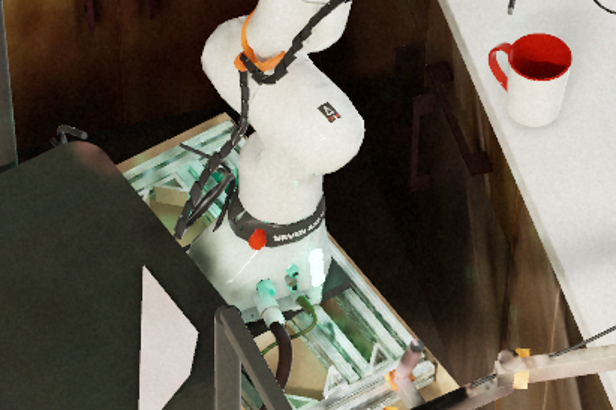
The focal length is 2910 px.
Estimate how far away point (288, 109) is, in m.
3.617
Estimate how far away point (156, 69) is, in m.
5.028
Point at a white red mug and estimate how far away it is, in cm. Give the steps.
Pixel: (534, 72)
Endpoints: (520, 37), (555, 117)
Apparent size = √((555 − 520)² + (117 − 37)²) = 87 px
Actual size ≈ 12.6 cm
Depth = focal length × actual size / apparent size = 2910 × 12.6 / 87 = 421.4 cm
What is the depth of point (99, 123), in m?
5.101
